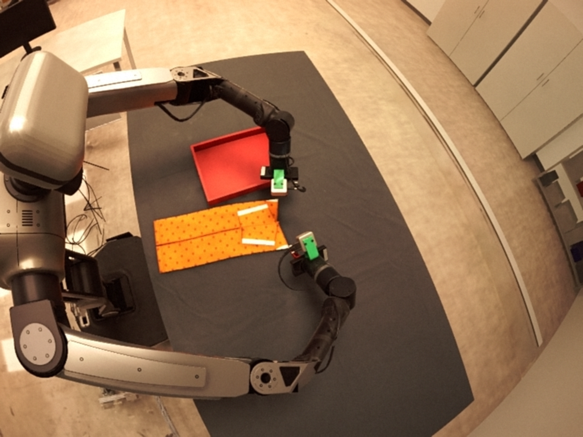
Now determine: the spot at (143, 331) or the spot at (170, 278), which is farther from the camera?
Of the two, the spot at (143, 331) and the spot at (170, 278), the farther is the spot at (143, 331).
does the spot at (263, 88) sit further than 23 inches away from the lens
yes
How far is the spot at (168, 344) from where the picture was taken? Give it in inches.
The spot at (168, 344) appears at a camera distance of 56.5 inches.
